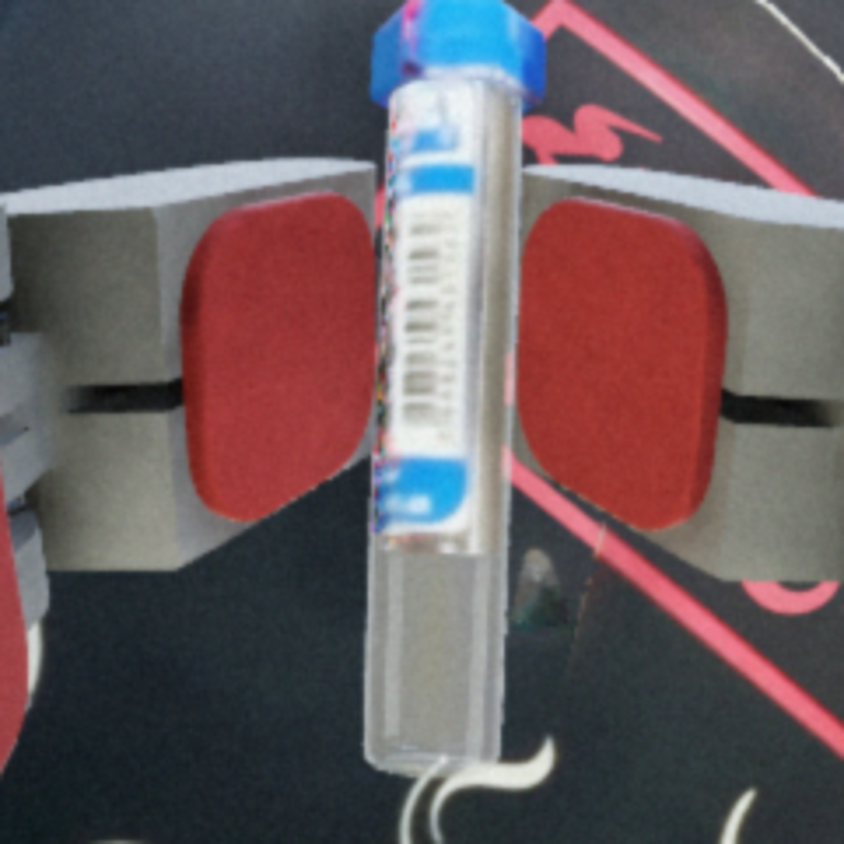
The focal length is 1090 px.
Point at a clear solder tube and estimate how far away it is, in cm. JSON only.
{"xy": [450, 313], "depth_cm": 12.7}
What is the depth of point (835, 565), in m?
0.10
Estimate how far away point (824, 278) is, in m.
0.09
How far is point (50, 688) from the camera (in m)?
0.17
